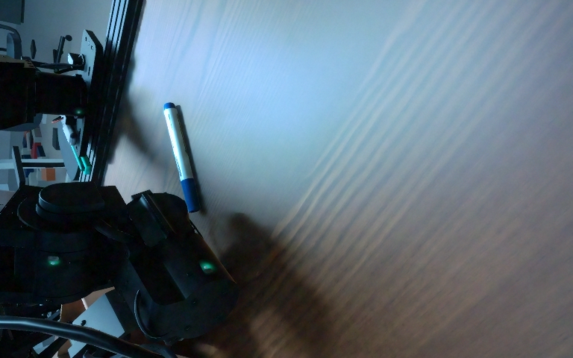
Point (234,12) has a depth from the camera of 0.34 m.
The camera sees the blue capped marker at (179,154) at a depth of 0.40 m.
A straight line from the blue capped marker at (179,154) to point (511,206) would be 0.33 m long.
